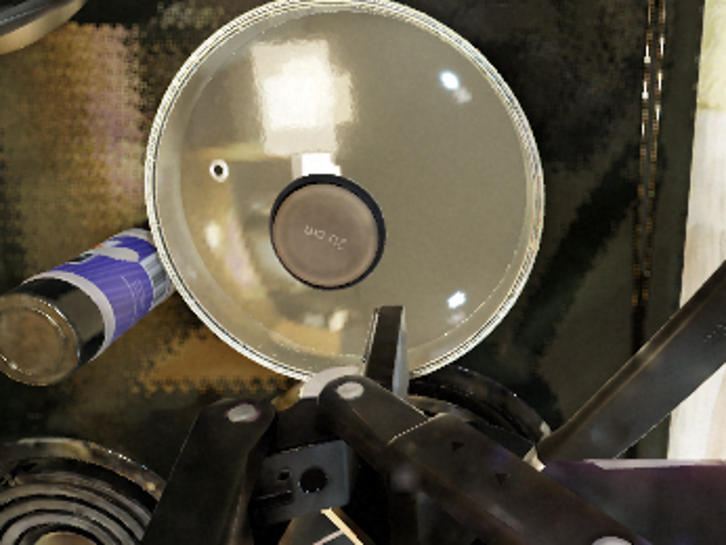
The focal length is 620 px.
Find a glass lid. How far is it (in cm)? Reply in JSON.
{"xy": [397, 202], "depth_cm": 30.1}
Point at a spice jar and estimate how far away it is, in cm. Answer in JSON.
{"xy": [135, 275], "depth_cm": 31.8}
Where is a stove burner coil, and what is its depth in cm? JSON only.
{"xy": [89, 541], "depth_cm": 42.5}
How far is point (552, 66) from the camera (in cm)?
32.6
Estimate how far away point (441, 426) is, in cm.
9.4
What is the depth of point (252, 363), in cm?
38.9
